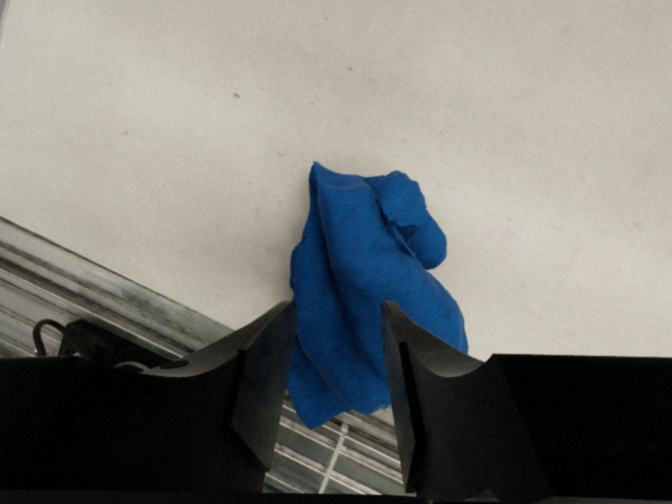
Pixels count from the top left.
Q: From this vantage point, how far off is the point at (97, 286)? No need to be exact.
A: About 35 cm
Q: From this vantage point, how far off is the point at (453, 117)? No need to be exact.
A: About 26 cm
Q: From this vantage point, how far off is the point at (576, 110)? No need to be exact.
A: About 25 cm
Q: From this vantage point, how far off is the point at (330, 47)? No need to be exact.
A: About 27 cm
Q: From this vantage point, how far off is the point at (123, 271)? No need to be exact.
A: About 32 cm
